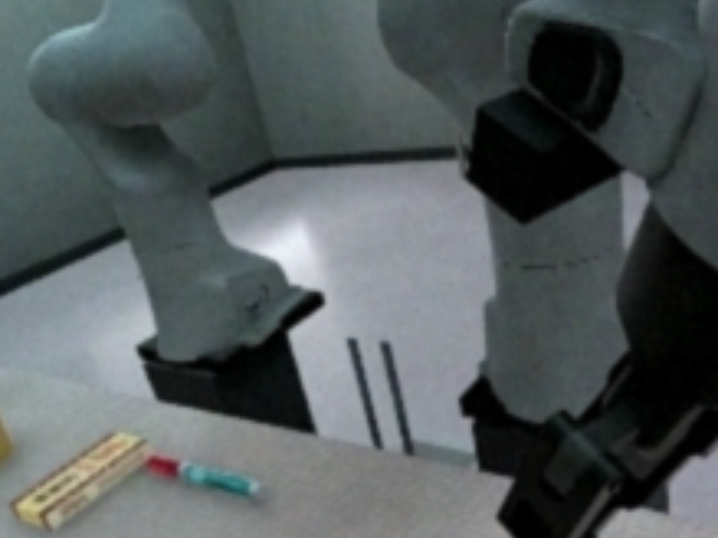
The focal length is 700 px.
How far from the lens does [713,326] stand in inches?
6.69

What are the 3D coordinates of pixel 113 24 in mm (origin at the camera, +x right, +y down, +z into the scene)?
(-247, -240, 771)

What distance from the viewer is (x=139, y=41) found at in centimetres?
74.6

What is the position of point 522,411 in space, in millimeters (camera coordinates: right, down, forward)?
(147, 130, 607)

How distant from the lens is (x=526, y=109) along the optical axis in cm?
20.0

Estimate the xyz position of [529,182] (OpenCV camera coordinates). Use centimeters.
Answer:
(4.7, -2.2, 19.4)

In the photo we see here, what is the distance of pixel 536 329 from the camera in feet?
1.903

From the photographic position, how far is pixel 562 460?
7.57 inches

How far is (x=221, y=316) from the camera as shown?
881mm

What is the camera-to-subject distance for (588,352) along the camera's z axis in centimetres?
57.3

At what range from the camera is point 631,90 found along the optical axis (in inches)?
6.63

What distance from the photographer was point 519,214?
0.203 metres
